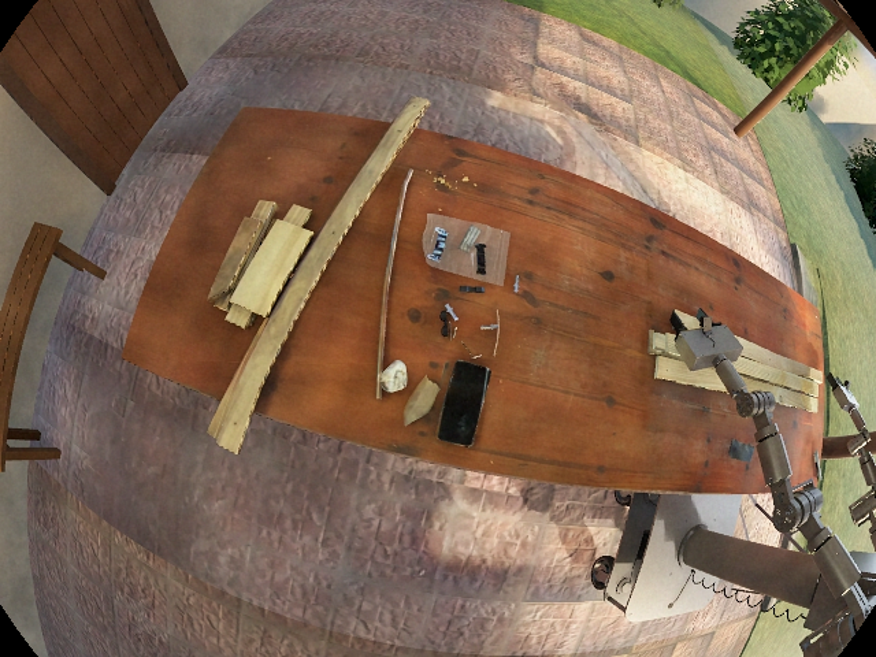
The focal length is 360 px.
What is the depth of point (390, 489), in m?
1.30
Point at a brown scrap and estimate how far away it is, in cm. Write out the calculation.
Position in the image: (423, 400)
Edge pixels: (410, 422), (431, 381)
Apparent span = √((431 − 410)² + (422 − 381)²) = 46 px
Physical span ≈ 8.5 cm
Distance = focal length × physical span / apparent span = 360 × 8.5 / 46 = 66.5 cm
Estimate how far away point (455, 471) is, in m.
1.34
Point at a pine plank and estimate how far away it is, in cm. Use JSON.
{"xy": [763, 355], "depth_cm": 76.6}
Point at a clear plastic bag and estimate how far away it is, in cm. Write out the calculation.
Position in the image: (456, 260)
Edge pixels: (423, 237), (506, 258)
Apparent span = √((506 − 423)² + (258 − 237)²) = 86 px
Physical span ≈ 18.0 cm
Distance = focal length × physical span / apparent span = 360 × 18.0 / 86 = 75.3 cm
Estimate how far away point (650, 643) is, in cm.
117.7
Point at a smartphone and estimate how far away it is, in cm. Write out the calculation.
Position in the image: (459, 419)
Edge pixels: (451, 443), (474, 364)
Apparent span = √((474 − 451)² + (443 − 364)²) = 82 px
Physical span ≈ 15.4 cm
Distance = focal length × physical span / apparent span = 360 × 15.4 / 82 = 67.6 cm
